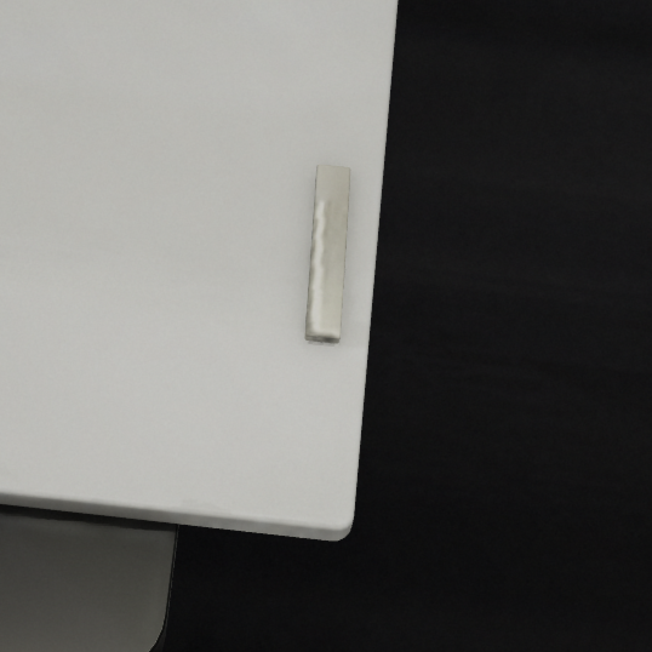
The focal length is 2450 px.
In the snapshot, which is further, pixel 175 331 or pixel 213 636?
pixel 213 636

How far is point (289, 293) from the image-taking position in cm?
68.5

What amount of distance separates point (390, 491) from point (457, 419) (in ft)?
0.245

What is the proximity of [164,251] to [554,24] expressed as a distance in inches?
48.63

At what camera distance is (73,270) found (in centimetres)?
68.2

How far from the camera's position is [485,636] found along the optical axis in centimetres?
162.5

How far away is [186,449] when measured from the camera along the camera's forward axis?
65.7cm

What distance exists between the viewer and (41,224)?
0.689m

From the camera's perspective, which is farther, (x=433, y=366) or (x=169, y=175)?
(x=433, y=366)

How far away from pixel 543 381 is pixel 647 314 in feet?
0.324

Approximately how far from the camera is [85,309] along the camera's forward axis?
67.6 centimetres

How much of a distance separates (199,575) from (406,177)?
0.355 m

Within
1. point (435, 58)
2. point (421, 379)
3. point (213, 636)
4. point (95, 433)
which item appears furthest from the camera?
point (435, 58)

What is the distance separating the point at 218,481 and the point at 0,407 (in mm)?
62

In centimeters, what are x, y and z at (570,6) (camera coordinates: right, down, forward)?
(19.0, -24.8, 189.5)

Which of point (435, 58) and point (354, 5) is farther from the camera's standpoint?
point (435, 58)

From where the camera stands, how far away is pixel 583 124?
1841 mm

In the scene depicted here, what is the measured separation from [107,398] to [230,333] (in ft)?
0.130

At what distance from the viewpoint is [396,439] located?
1.691 metres

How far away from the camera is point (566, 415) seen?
1.715 meters

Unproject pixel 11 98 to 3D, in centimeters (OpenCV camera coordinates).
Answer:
(-9.1, -6.6, 70.9)

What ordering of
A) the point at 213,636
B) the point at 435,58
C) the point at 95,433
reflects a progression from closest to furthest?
the point at 95,433, the point at 213,636, the point at 435,58

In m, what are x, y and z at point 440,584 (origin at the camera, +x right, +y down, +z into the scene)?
(0.077, 0.173, 1.640)
